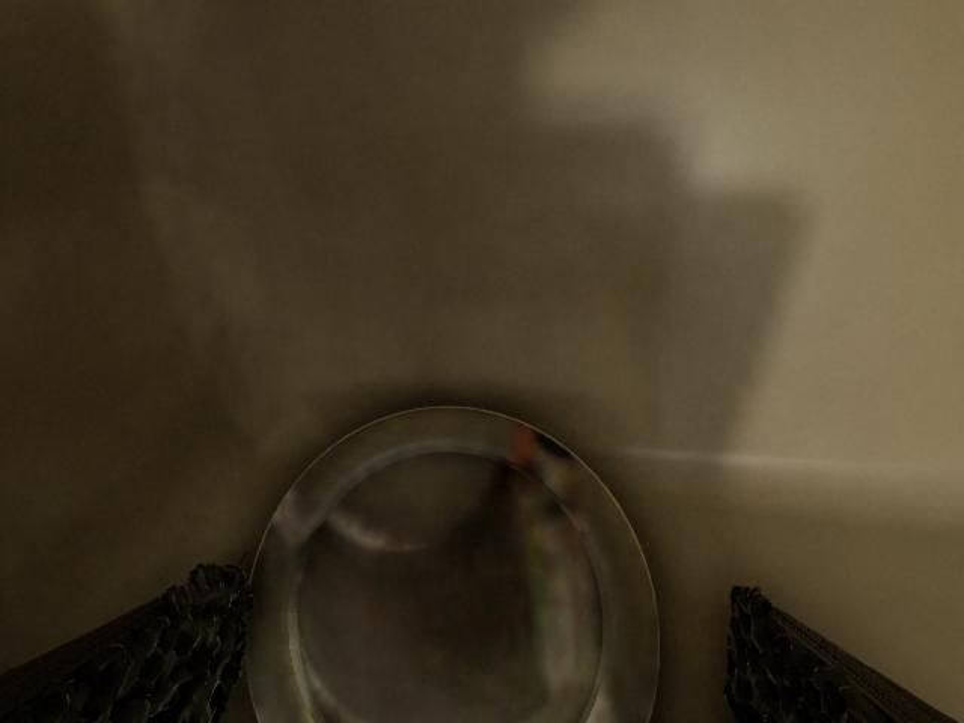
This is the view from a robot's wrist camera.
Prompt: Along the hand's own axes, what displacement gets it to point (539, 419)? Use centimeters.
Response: right 1.1 cm; up 2.3 cm; forward 2.9 cm

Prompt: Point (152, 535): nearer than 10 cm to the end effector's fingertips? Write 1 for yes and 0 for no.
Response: 1

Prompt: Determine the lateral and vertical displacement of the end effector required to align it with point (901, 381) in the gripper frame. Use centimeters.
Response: right 7.7 cm; up 3.5 cm

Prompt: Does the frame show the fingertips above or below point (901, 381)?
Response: below

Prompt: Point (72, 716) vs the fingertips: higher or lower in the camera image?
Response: lower

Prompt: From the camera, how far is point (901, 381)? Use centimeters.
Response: 9.8 cm

